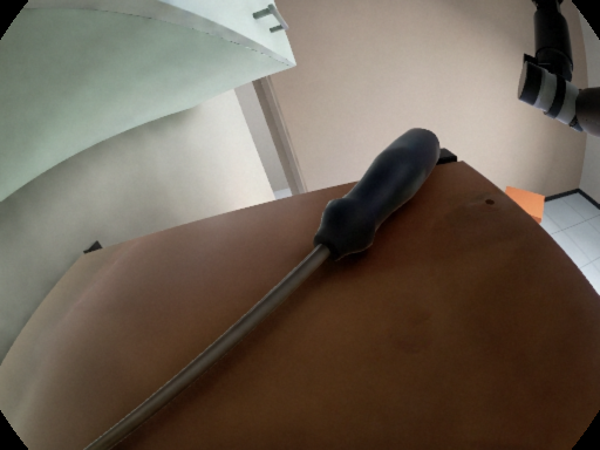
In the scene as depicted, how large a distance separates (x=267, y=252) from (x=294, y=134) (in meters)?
1.79

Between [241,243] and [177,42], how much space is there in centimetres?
13.6

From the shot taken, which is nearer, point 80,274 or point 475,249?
point 475,249

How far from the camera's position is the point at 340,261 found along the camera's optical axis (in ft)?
0.28

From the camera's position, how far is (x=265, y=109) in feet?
5.05

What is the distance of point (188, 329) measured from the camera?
0.253 feet

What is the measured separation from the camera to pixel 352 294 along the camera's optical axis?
0.235ft

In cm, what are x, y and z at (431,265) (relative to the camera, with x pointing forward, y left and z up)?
(7.0, -4.3, -1.3)

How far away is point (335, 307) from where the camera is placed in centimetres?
6.9

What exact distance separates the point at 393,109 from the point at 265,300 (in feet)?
6.14

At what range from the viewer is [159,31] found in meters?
0.08

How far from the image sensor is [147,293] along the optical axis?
4.09 inches

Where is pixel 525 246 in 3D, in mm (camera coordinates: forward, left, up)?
(58, -78, -8)

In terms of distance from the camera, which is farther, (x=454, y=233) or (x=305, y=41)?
(x=305, y=41)

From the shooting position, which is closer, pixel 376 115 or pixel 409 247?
pixel 409 247

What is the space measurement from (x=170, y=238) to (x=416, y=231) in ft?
0.49

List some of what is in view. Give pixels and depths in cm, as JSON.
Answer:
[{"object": "blue handled screwdriver", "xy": [374, 192], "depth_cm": 8.4}]

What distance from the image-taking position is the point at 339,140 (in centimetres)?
174.6
